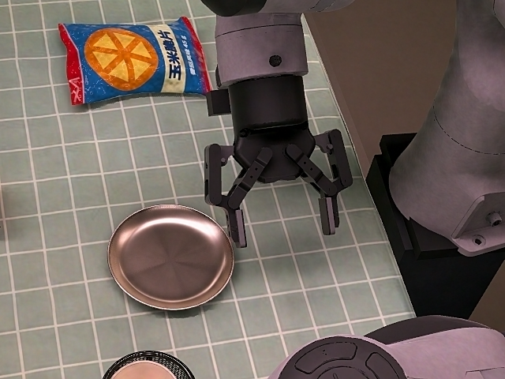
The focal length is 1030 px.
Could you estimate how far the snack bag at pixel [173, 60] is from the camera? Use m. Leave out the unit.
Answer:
1.26
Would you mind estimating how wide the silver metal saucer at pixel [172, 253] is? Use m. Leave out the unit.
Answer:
0.14
